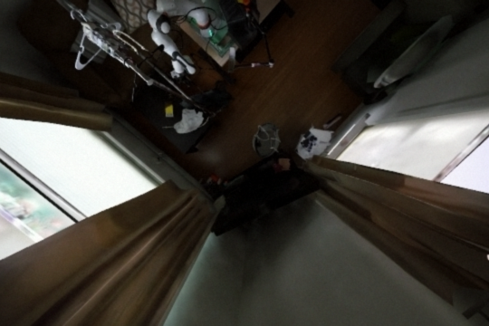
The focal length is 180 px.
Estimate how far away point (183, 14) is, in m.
1.36
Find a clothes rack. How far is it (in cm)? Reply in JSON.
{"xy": [150, 81], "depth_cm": 96.1}
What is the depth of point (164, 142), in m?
2.67
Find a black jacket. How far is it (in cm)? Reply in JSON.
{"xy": [211, 100], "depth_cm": 209.6}
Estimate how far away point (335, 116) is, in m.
2.44
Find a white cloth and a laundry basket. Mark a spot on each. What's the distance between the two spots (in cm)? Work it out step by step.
White cloth: pixel (188, 122), depth ≈ 209.5 cm
Laundry basket: pixel (265, 148), depth ≈ 259.0 cm
Gap in the image plane ≈ 99.2 cm
Depth gap = 259.0 − 209.5 = 49.5 cm
Straight-line distance = √(gap in the image plane² + depth gap²) = √(99.2² + 49.5²) = 110.9 cm
